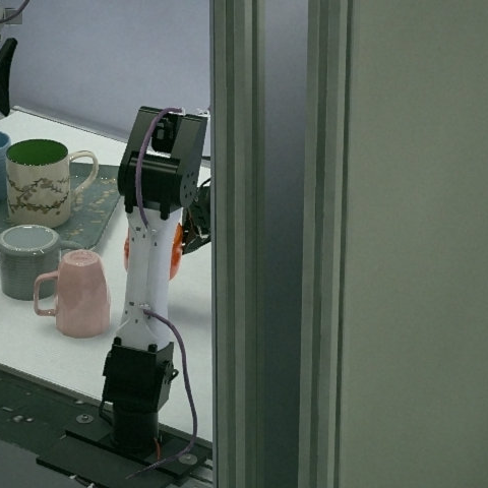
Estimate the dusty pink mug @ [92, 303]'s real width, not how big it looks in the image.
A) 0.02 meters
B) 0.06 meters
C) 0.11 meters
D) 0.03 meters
C
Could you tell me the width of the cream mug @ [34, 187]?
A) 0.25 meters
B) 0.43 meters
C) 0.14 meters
C
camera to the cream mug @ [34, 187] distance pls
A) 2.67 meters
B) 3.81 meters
B
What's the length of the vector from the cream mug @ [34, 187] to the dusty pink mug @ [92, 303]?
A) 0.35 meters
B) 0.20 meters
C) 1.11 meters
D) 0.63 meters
A
